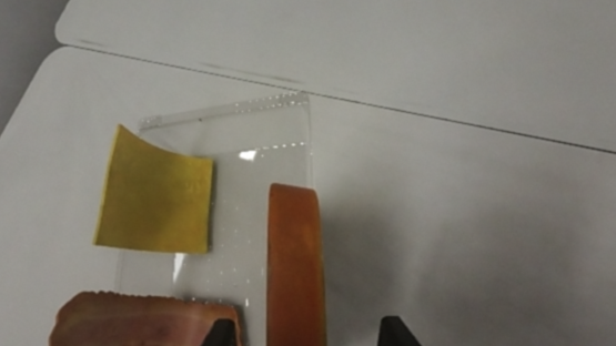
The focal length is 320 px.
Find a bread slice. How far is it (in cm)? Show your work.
Position in the image: (293, 326)
Edges: (266, 327), (326, 327)
Apparent size = 326 − 266 = 60 px
True size ≈ 1.7 cm
Distance = focal length × true size / apparent size = 320 × 1.7 / 60 = 9.1 cm
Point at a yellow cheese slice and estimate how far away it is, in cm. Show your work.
Position in the image: (152, 213)
Edges: (104, 184), (209, 204)
Apparent size = √((209 − 104)² + (204 − 184)²) = 107 px
True size ≈ 7.8 cm
Distance = focal length × true size / apparent size = 320 × 7.8 / 107 = 23.3 cm
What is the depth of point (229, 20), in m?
0.312
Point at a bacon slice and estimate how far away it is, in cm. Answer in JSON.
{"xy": [143, 323], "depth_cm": 21.6}
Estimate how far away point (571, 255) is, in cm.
18.8
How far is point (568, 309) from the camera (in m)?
0.182
